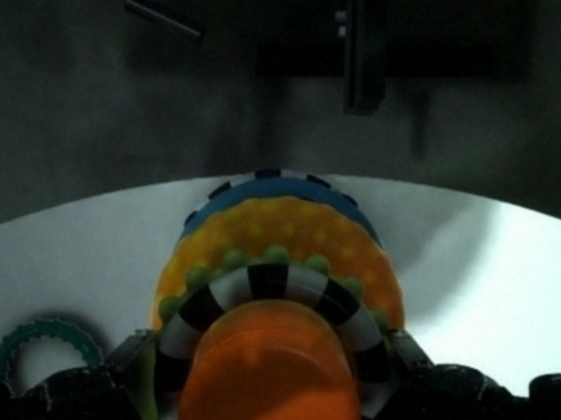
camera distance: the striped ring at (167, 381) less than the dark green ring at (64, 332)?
Yes
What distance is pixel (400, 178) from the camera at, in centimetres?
About 130.9 centimetres
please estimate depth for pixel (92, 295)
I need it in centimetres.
About 30.7 centimetres
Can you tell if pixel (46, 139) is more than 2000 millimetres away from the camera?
No
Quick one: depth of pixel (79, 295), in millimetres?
About 307 millimetres
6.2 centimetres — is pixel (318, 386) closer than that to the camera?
No
